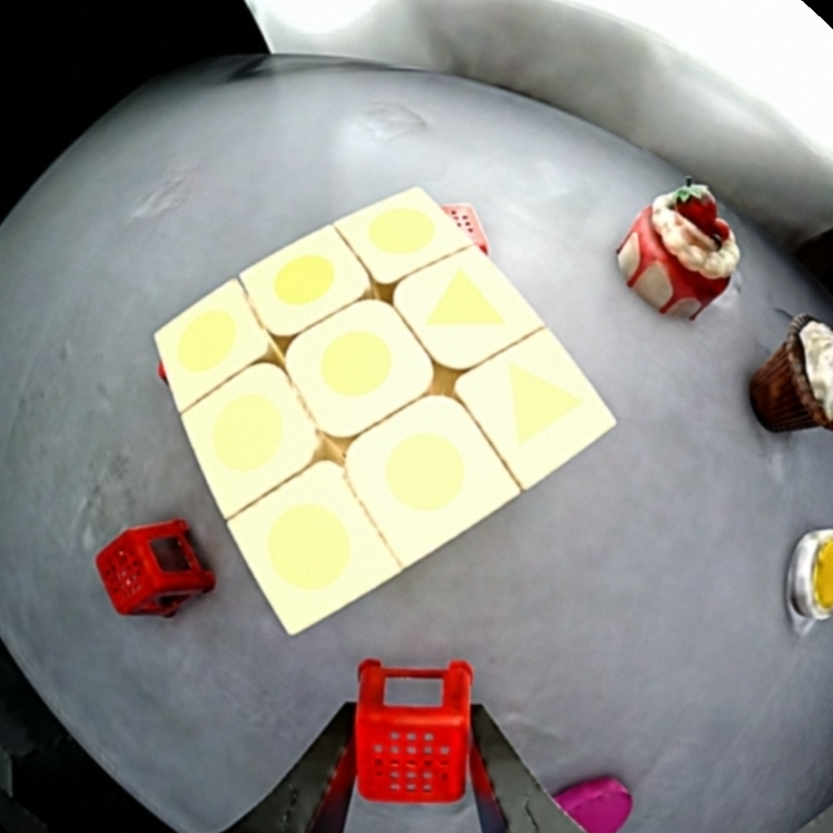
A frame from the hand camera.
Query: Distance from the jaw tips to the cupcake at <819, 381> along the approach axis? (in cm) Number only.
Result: 5.1
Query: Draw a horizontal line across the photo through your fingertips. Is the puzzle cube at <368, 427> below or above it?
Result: above
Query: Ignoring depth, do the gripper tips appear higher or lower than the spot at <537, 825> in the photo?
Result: higher
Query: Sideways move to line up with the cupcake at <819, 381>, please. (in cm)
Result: right by 19.9
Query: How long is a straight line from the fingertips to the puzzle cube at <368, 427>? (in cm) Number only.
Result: 8.6
